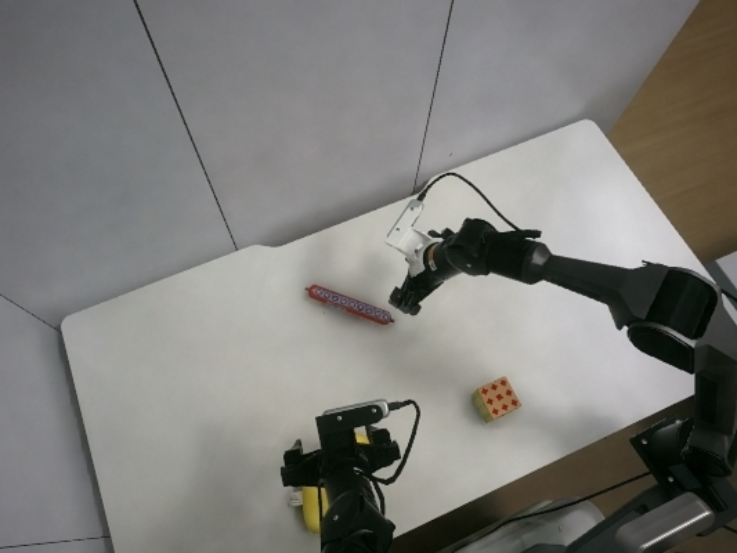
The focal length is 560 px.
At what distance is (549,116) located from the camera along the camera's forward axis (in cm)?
119.3

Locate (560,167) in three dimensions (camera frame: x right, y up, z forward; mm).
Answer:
(410, 232, 1211)

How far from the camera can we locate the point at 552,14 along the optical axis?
0.894 metres

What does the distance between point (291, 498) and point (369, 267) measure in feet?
1.472

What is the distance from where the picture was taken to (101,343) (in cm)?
102.4

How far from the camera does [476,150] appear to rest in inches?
46.51

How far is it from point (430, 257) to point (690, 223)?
1593 millimetres

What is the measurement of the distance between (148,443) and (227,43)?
26.80 inches

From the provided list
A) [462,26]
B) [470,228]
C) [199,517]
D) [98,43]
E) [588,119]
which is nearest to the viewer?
[98,43]

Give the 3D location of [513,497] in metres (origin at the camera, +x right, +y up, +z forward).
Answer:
(0.425, -0.648, 1.654)

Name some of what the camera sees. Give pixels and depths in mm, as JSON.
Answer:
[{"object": "red wrapped sausage stick", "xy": [365, 310], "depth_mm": 1040}, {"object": "patterned cube", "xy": [495, 397], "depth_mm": 957}]

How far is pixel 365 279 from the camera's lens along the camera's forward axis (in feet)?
3.589

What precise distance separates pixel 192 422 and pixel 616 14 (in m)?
1.019

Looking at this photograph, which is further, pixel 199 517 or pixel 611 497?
pixel 611 497

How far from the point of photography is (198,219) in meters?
0.955

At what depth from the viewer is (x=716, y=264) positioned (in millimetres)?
1582

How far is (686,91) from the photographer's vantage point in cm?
226.9

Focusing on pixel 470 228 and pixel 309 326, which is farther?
pixel 309 326
